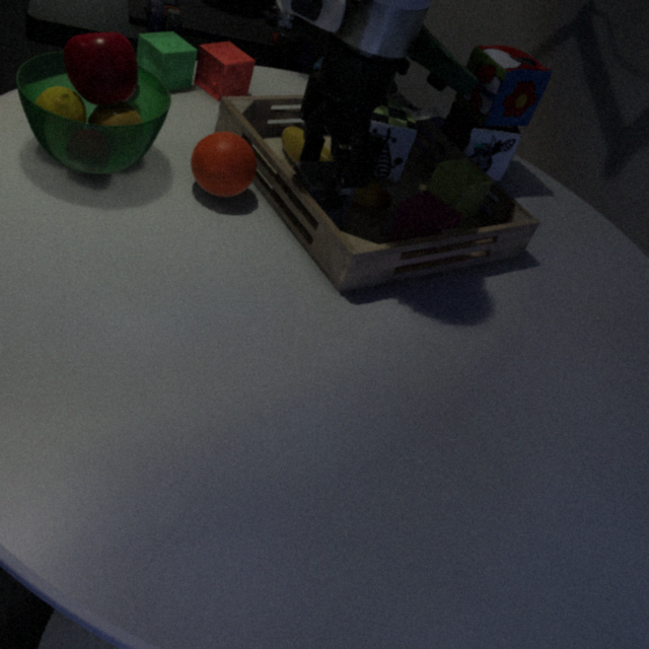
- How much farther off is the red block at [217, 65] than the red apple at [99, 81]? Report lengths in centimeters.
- approximately 20.5 cm
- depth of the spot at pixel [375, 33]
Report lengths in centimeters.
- approximately 65.9 cm
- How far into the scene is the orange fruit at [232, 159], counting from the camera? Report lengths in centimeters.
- approximately 77.2 cm
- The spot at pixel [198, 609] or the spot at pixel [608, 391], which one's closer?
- the spot at pixel [198, 609]
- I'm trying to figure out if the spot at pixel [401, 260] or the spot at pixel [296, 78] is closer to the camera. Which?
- the spot at pixel [401, 260]
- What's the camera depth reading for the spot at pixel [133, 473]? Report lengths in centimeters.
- approximately 53.8 cm
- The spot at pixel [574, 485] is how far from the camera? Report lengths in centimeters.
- approximately 65.2 cm
